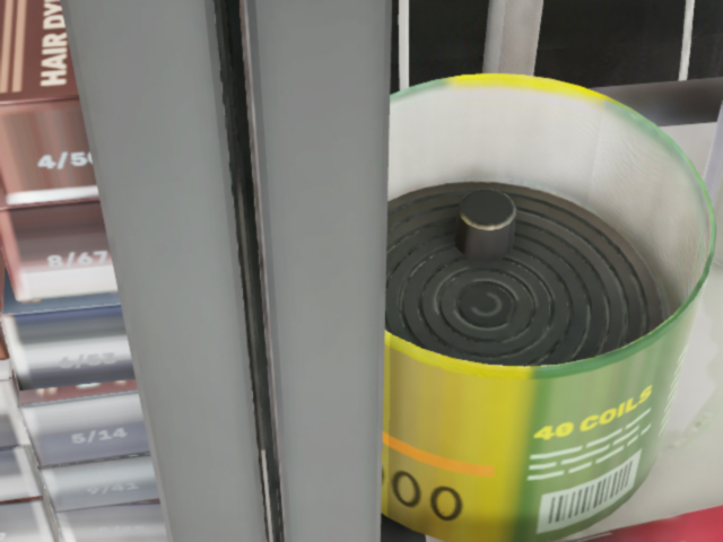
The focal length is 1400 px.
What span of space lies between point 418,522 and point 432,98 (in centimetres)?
15.4

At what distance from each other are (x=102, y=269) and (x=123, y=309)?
0.361 feet

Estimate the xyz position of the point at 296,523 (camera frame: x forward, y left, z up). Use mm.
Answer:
(353, 16, -64)

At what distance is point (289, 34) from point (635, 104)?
445 mm

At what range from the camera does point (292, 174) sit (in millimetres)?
262

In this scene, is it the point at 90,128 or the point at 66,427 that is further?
the point at 66,427

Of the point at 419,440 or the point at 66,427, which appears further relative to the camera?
the point at 419,440

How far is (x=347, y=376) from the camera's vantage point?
0.310m

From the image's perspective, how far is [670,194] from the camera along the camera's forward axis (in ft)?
1.642

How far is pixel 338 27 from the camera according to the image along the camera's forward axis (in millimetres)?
238

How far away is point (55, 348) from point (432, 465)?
0.135 metres

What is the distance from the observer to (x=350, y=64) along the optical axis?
245 mm

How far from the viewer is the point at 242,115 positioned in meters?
0.611

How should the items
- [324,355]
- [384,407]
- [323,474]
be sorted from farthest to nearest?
[384,407]
[323,474]
[324,355]

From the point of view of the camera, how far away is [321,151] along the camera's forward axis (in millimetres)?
259

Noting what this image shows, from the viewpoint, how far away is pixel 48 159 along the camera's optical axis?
0.357 meters

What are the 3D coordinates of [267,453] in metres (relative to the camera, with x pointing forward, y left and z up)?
(0.804, 0.054, -0.105)

